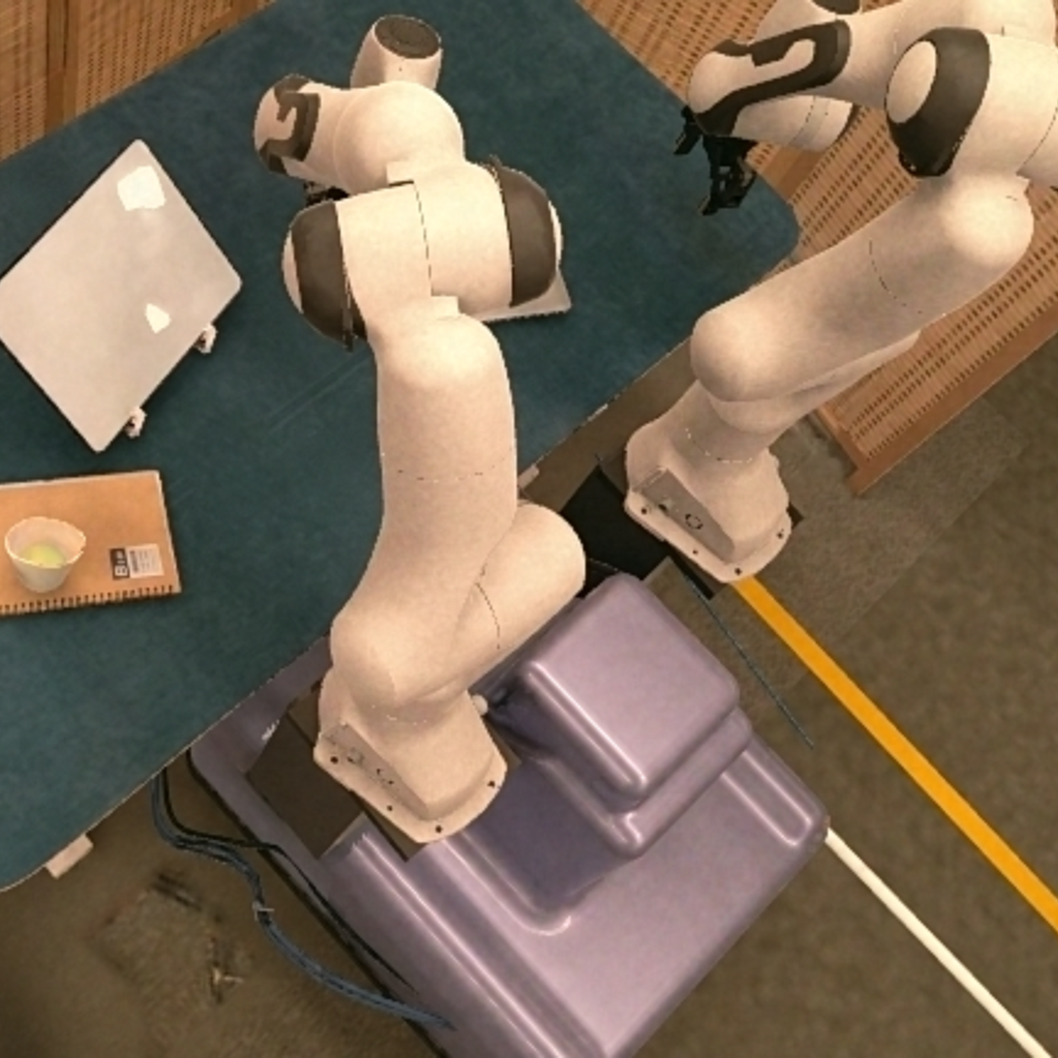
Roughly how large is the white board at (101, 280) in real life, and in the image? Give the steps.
Real span ≈ 22.3 cm
Opposite edges: (46, 227), (183, 359)
Span in the image = √((183 − 46)² + (359 − 227)²) = 190 px
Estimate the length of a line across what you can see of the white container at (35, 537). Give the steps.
Real span ≈ 7.7 cm
Opposite edges: (10, 530), (70, 570)
Span in the image = √((70 − 10)² + (570 − 530)²) = 72 px
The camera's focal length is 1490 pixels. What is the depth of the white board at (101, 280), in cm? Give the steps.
Depth = focal length × real span ÷ span in the image = 1490 × 22.3 ÷ 190 = 174.9 cm
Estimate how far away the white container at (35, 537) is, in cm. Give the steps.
Depth = focal length × real span ÷ span in the image = 1490 × 7.7 ÷ 72 = 159.3 cm
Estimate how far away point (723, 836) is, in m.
2.050
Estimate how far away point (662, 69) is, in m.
2.531
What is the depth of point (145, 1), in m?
2.536
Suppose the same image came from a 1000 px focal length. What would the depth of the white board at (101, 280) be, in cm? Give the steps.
Depth = focal length × real span ÷ span in the image = 1000 × 22.3 ÷ 190 = 117.4 cm
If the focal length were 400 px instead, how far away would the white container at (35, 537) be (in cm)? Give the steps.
Depth = focal length × real span ÷ span in the image = 400 × 7.7 ÷ 72 = 42.8 cm
